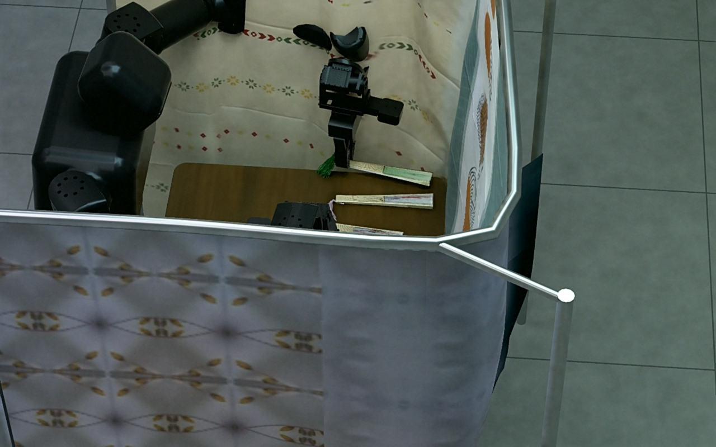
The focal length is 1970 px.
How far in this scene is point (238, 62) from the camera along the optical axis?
13.907ft

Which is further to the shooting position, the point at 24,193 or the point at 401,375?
the point at 24,193

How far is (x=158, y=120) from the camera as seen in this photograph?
4410mm

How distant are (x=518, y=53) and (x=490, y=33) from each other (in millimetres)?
2263

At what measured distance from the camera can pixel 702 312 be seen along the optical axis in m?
4.986

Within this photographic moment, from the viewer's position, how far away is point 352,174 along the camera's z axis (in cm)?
429.5

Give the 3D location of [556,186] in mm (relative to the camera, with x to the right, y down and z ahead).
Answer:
(532, -98, 5280)

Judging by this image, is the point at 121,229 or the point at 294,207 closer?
the point at 121,229

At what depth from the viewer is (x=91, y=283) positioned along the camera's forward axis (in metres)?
3.051

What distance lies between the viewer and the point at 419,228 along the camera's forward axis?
418.8 centimetres

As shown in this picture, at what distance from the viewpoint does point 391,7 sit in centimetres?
408.0

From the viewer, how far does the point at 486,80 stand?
3534mm

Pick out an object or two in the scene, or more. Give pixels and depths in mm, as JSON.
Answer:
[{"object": "green folding fan", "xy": [413, 175], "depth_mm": 4255}, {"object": "white folding fan", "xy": [417, 200], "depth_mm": 4228}]

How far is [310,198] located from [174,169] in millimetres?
312

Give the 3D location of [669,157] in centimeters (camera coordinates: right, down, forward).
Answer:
(84.8, -18.0, 535.2)

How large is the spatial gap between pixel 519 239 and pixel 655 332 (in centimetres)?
190.5

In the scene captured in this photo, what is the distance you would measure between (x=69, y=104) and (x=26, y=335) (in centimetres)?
73.0

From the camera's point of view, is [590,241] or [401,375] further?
[590,241]
